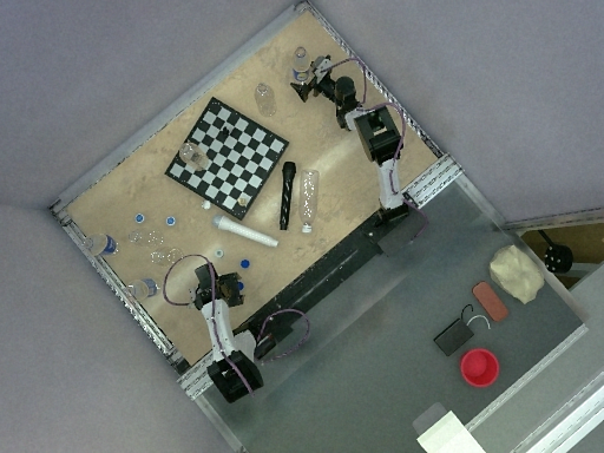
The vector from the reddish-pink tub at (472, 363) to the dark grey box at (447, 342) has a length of 0.12 m.
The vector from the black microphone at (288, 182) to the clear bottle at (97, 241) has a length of 0.62 m.
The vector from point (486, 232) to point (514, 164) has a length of 0.34 m.
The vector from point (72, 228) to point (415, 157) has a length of 1.23 m.
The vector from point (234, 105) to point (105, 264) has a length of 0.71 m.
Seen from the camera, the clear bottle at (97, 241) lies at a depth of 1.30 m.
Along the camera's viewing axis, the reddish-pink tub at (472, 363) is 1.44 m out.
